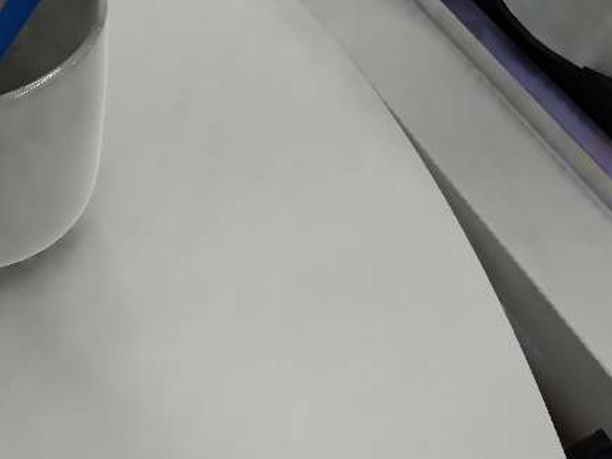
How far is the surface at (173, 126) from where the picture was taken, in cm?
27.9
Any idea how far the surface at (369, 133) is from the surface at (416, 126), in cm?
3.4
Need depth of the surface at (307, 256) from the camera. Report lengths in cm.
25.8
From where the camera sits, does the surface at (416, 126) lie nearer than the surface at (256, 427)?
No
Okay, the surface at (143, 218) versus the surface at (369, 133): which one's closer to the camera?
surface at (143, 218)
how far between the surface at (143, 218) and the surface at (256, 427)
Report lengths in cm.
9.5
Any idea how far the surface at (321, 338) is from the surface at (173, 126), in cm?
12.0
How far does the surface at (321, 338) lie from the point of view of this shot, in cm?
23.8
